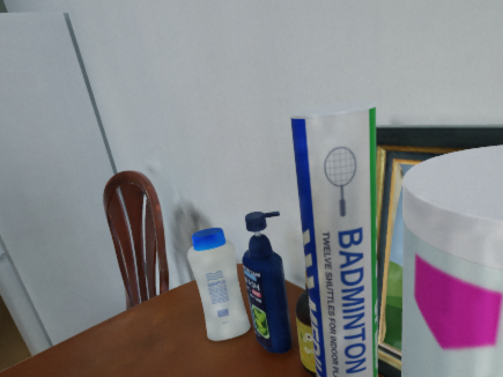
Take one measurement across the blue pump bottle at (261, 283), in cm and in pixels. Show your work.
True size ≈ 6.6 cm
Edge pixels: (246, 285), (285, 280)
Size in pixels = √((285 - 246)² + (285 - 280)²) = 39 px
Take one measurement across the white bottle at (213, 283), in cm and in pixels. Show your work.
True size ≈ 7.1 cm
Edge pixels: (198, 287), (237, 279)
Size in pixels = √((237 - 198)² + (287 - 279)²) = 40 px
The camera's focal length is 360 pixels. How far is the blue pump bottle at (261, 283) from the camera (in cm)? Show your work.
Depth = focal length × true size / size in pixels = 360 × 6.6 / 39 = 60.9 cm
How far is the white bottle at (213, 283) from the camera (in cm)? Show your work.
Depth = focal length × true size / size in pixels = 360 × 7.1 / 40 = 63.9 cm
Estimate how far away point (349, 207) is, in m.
0.29
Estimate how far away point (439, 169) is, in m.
0.10
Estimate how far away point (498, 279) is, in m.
0.07
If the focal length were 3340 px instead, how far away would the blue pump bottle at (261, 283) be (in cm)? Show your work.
Depth = focal length × true size / size in pixels = 3340 × 6.6 / 39 = 565.2 cm
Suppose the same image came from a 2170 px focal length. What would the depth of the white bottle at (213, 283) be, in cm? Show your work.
Depth = focal length × true size / size in pixels = 2170 × 7.1 / 40 = 385.2 cm
